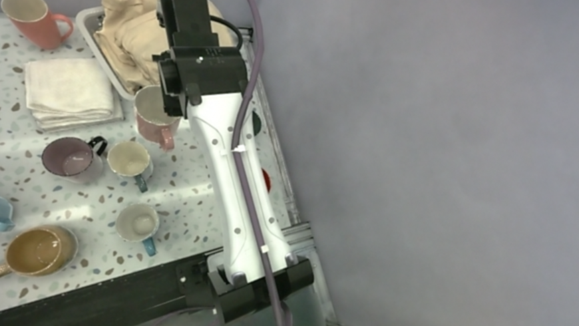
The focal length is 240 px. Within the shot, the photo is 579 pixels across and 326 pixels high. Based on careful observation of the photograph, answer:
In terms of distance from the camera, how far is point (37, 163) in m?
0.53

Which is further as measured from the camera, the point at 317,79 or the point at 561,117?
the point at 317,79

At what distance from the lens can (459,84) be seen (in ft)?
1.16

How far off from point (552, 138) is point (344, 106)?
1.080ft

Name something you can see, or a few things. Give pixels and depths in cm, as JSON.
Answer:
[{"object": "dark green cup", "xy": [122, 154], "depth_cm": 55.9}, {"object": "purple cup", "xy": [71, 159], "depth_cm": 55.4}, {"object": "white folded cloths", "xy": [65, 87], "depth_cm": 57.3}, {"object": "coral pink cup", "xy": [28, 14], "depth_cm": 57.3}, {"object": "tan brown cup", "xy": [32, 261], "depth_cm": 46.4}]

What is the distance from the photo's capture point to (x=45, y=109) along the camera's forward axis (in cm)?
54.3

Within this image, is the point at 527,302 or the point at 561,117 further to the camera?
the point at 527,302

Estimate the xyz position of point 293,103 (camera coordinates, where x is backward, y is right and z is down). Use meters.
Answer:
(-0.737, 0.007, -0.176)

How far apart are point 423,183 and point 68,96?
2.655 ft

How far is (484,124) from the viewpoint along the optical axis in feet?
1.10

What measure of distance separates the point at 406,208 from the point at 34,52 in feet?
3.14

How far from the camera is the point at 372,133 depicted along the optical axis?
49.5 centimetres

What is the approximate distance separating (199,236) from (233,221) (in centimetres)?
47.3

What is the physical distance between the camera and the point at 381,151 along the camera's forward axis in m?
0.48

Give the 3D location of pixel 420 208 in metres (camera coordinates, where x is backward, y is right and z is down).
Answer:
(-0.429, 0.224, 0.081)

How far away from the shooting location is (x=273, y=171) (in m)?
0.77

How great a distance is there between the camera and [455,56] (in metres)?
0.35

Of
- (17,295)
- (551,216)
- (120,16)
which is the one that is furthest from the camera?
(120,16)
